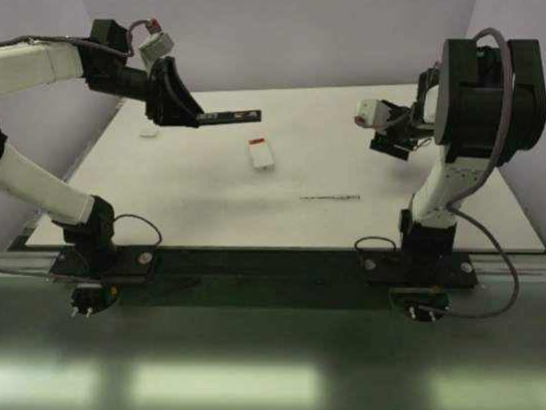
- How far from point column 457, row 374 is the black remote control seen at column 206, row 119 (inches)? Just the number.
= 24
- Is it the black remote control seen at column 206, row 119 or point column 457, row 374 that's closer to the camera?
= point column 457, row 374
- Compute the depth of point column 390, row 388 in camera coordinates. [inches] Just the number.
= 22
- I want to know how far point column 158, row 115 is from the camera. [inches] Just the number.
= 27
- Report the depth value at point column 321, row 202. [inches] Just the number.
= 33
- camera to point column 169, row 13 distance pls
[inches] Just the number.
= 45
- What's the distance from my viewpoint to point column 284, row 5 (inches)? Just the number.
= 44
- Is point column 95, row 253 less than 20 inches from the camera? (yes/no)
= no
